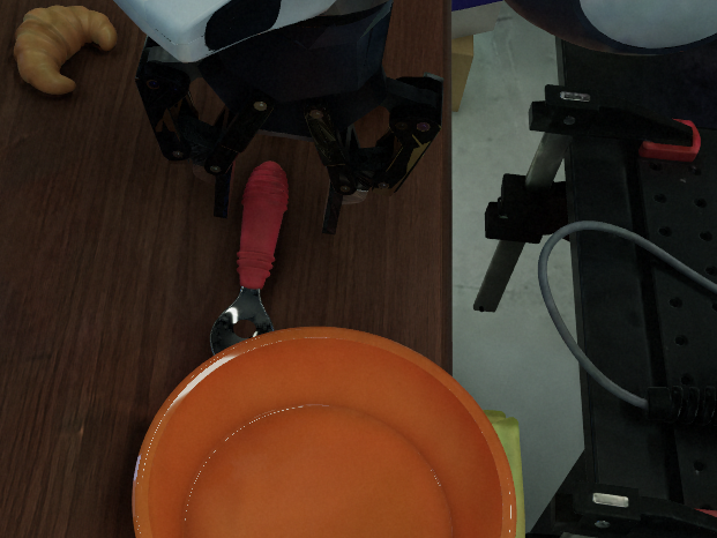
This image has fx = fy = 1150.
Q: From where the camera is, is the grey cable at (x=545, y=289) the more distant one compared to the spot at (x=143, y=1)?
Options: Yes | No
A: Yes
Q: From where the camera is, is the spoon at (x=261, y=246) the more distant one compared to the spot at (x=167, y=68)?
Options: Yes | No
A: Yes
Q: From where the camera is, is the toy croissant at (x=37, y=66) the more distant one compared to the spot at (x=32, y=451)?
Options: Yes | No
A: Yes
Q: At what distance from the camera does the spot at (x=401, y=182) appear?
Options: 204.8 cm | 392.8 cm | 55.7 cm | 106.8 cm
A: 55.7 cm
